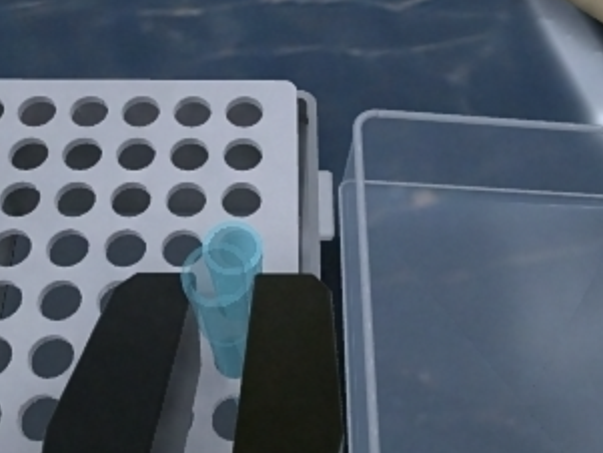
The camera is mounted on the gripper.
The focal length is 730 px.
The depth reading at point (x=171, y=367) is 8.1 centimetres.
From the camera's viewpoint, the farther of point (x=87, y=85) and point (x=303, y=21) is point (x=303, y=21).
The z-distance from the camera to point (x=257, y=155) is 18.1 centimetres.
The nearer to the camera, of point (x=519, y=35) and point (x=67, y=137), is point (x=67, y=137).
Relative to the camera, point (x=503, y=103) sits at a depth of 22.7 centimetres.
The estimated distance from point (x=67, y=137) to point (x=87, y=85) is 1.4 centimetres.
